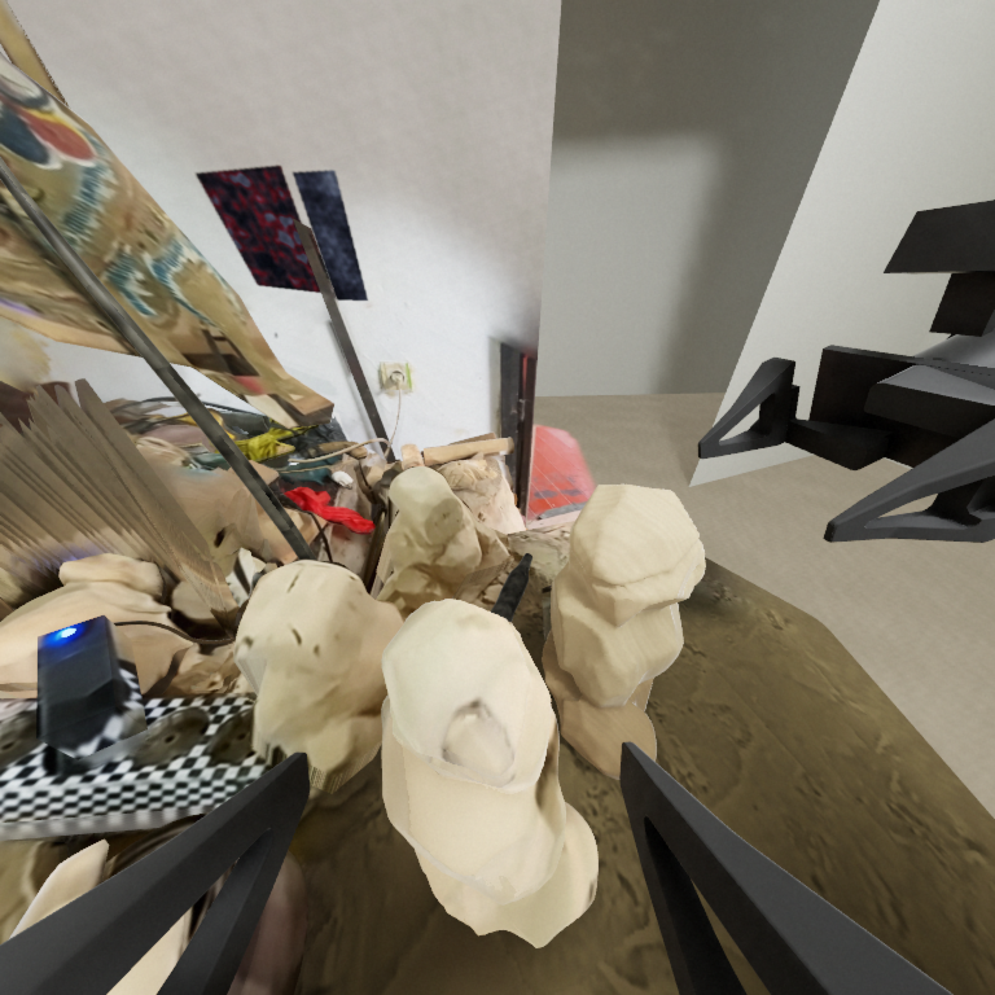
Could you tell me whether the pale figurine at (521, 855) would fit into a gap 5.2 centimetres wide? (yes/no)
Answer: no
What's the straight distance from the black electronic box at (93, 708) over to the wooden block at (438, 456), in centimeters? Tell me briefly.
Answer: Best guess: 64.3 centimetres.
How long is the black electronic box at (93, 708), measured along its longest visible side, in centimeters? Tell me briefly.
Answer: I'd say 7.8 centimetres.
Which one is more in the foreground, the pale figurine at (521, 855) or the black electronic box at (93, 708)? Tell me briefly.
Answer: The pale figurine, it seems.
